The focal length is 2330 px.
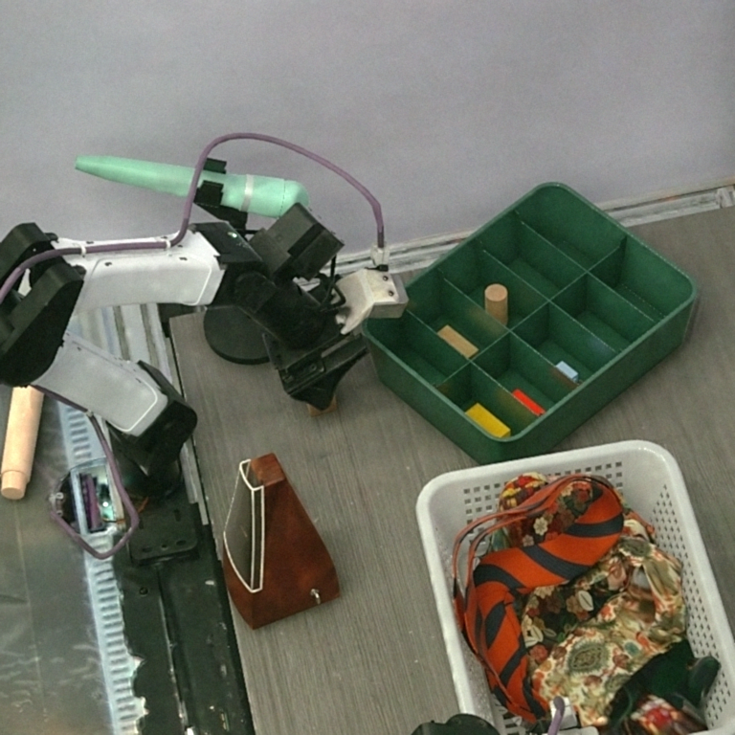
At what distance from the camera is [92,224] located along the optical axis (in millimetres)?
2616

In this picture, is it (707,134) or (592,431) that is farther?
(707,134)

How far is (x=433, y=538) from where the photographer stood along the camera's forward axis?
7.544ft

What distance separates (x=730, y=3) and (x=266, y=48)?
20.46 inches

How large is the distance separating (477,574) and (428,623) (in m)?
0.11

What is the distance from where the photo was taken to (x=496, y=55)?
2.55 m

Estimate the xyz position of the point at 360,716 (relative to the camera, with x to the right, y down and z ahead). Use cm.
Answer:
(-0.7, 34.4, 230.3)

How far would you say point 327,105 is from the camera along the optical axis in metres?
2.55

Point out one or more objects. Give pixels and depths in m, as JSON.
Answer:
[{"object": "dark green tie", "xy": [657, 672], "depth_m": 2.246}, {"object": "brown metronome", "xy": [263, 559], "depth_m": 2.299}]

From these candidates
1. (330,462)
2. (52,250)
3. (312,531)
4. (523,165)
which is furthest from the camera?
(523,165)

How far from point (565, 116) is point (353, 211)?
0.875 ft

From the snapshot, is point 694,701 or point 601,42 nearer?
point 694,701

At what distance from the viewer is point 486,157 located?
2.67 m

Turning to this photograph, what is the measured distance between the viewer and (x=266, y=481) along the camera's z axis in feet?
7.35

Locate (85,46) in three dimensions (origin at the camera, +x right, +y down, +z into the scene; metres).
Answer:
(-0.291, -0.331, 2.409)

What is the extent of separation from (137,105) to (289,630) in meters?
0.58

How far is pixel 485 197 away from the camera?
8.943ft

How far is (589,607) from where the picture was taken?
2.29m
